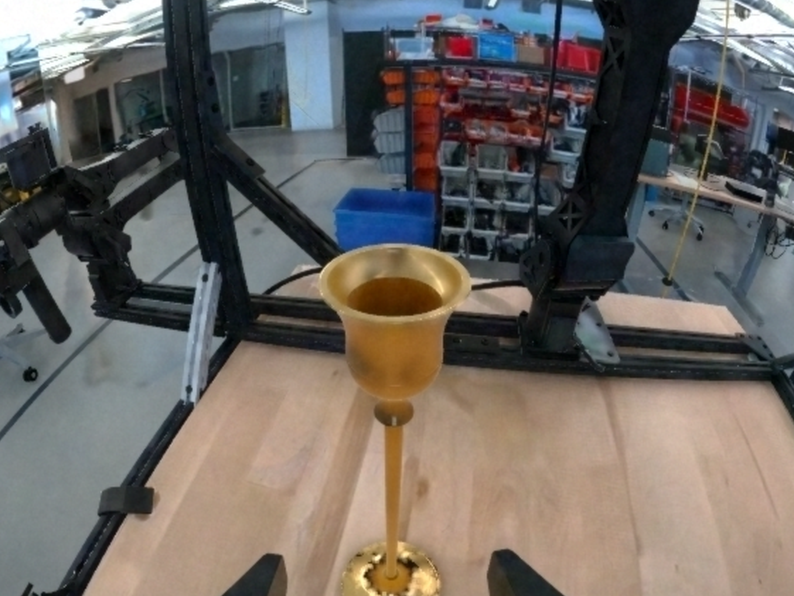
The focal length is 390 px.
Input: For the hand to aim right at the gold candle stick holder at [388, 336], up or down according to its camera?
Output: To line up on the gold candle stick holder, the camera view shows the gripper should go up.
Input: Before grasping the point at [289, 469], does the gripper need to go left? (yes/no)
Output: yes
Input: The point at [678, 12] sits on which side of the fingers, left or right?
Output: With the gripper as reference, the point at [678, 12] sits to the right.
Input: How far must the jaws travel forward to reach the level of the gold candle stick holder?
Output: The gripper's remaining advance to be level with the gold candle stick holder is 0.4 in.
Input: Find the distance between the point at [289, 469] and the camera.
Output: The distance from the camera to the point at [289, 469] is 11.8 in.
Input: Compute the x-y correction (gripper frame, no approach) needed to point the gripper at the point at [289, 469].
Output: The sideways and vertical offset from the gripper's axis to the point at [289, 469] is 3.0 in left and 4.6 in down.
